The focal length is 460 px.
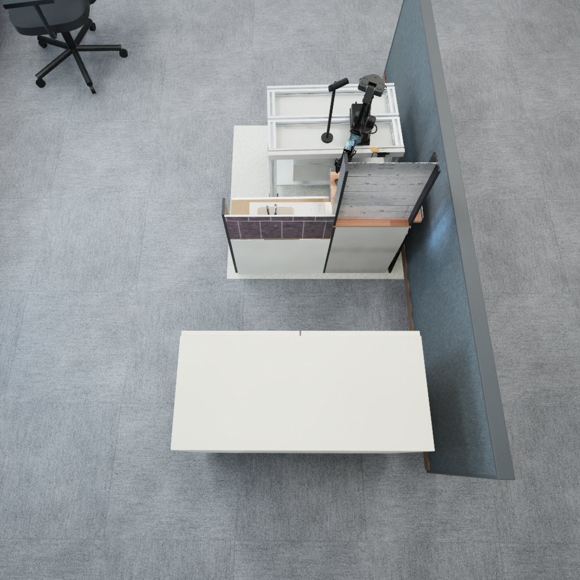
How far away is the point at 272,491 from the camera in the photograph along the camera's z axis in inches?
86.40

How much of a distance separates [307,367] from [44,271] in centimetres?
174.3

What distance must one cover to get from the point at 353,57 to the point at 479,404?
2.524m

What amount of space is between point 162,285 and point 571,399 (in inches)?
87.20

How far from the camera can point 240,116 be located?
2.949m

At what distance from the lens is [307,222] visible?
201.2cm

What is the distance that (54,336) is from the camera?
2.423 metres

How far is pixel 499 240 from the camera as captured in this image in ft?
8.769

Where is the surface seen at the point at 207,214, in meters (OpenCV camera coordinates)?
(-0.491, -0.451, 2.694)

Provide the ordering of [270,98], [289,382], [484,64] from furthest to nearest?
[484,64] > [270,98] > [289,382]

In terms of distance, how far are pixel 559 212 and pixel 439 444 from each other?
1.629 m

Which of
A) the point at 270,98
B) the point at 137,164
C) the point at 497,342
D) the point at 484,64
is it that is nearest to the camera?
the point at 270,98

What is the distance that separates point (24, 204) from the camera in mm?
2694

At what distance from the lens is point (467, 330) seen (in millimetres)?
1744

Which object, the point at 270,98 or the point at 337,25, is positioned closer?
the point at 270,98

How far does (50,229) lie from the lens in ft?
8.662

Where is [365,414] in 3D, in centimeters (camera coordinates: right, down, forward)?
(26.3, 43.4, 162.2)

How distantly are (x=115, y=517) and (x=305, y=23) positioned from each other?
3.318 m

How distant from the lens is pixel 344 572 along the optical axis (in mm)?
2090

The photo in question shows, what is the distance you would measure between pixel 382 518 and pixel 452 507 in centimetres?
32.8

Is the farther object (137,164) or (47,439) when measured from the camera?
(137,164)

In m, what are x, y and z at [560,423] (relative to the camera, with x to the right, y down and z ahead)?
(1.339, 0.656, 2.331)
